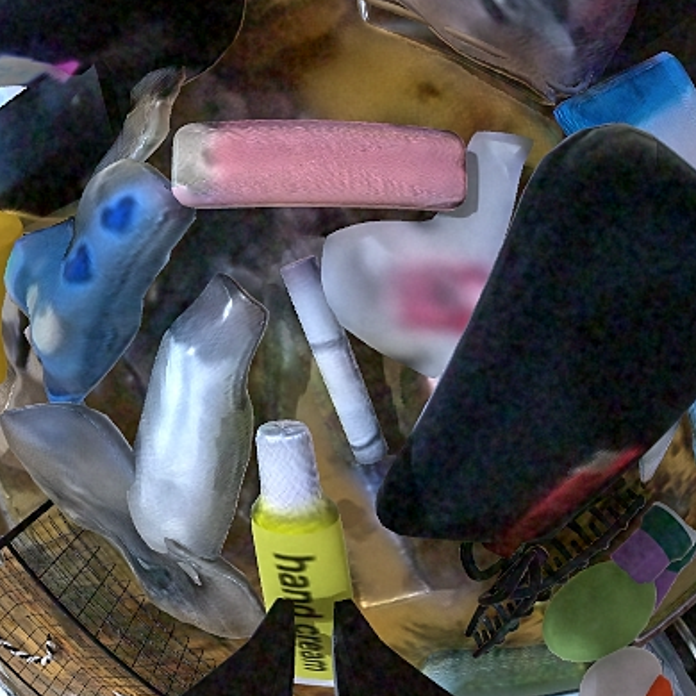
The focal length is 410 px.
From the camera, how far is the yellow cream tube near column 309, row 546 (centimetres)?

Looks like 8.1 cm.

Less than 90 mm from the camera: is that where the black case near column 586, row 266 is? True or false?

true

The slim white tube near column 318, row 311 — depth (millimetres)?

About 136 mm.

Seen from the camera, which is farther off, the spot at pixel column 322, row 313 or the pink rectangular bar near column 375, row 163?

The spot at pixel column 322, row 313 is more distant.

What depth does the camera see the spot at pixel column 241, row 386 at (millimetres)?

137 mm.

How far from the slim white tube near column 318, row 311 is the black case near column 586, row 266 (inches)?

The distance is about 3.5 in.

